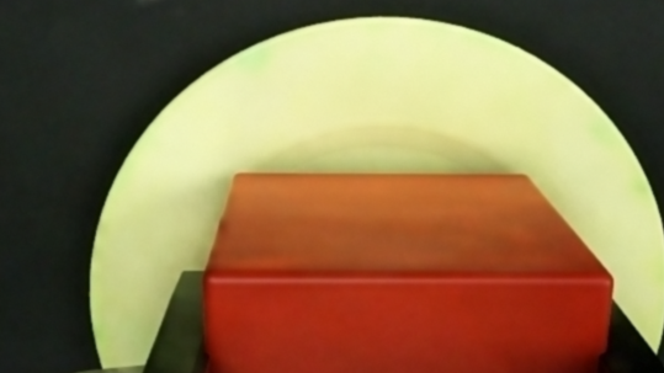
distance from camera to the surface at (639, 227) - 5.9 inches
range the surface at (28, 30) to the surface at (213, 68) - 1.2 inches
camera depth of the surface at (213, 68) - 5.6 inches
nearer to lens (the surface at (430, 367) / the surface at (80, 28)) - The surface at (430, 367)
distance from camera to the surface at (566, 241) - 4.5 inches
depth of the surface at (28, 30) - 5.7 inches
